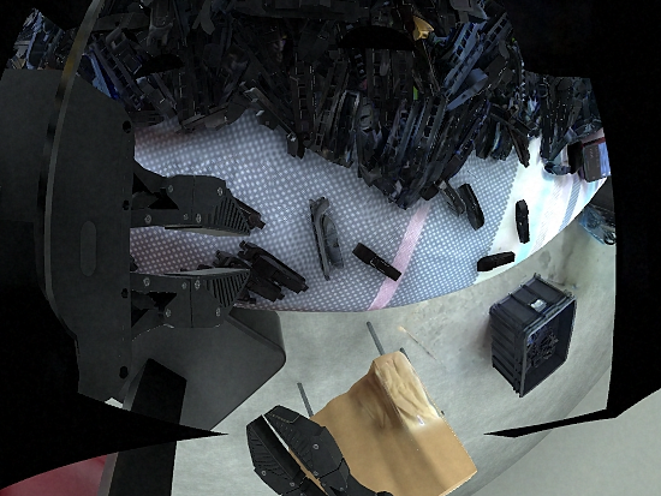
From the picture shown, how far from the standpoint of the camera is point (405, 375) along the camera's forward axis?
0.808 metres

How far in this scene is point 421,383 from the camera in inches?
30.82

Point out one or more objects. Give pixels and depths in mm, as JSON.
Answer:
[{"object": "black plastic strip", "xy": [442, 136], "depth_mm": 236}, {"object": "black plastic crate", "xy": [516, 352], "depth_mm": 1340}, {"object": "dark plastic strip", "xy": [316, 208], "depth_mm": 254}, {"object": "black plastic component", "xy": [359, 249], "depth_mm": 284}]

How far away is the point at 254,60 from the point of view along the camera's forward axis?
0.578 feet

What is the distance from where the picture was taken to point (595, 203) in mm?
1207

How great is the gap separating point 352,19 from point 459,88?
0.119m

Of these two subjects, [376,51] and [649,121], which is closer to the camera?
[649,121]

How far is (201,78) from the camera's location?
182 millimetres

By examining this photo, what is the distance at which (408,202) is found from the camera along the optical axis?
27.0cm

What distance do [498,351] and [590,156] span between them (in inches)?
63.75

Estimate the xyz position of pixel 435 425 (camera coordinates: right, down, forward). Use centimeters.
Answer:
(25.8, 43.7, 62.8)

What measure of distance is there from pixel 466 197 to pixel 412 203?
0.064 m

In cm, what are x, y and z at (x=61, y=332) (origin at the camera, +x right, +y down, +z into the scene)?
(-2.3, 0.7, 1.8)

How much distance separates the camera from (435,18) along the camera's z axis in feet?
0.506

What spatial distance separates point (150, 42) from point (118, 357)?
0.186 meters

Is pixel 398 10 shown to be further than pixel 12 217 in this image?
Yes

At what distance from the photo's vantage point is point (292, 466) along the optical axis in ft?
0.740
